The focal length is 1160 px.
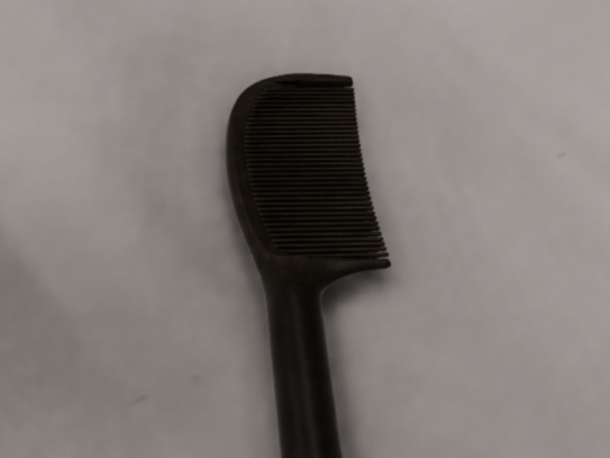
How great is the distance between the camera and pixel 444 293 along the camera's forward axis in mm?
401

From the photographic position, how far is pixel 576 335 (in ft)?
1.282

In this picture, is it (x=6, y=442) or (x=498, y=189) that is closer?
(x=6, y=442)

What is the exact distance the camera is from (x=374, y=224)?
41.1 centimetres

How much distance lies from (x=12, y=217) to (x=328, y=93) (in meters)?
0.132

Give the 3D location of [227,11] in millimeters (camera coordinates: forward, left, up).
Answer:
(502, 33, 92)

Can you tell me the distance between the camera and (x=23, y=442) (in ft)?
1.163

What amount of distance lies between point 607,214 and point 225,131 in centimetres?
14.7

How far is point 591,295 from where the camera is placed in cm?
40.3

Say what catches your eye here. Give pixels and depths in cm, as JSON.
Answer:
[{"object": "dark comb", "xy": [292, 251], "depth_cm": 39.8}]

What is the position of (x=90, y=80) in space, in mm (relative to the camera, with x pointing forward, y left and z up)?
(470, 86, 59)

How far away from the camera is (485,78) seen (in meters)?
0.478

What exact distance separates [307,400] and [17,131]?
176 millimetres

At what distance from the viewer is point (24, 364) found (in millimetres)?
375

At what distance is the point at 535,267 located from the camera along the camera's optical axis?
1.347 ft

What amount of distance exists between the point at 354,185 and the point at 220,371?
0.092 metres

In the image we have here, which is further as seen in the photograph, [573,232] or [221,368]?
[573,232]

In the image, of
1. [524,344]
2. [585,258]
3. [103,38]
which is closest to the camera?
[524,344]
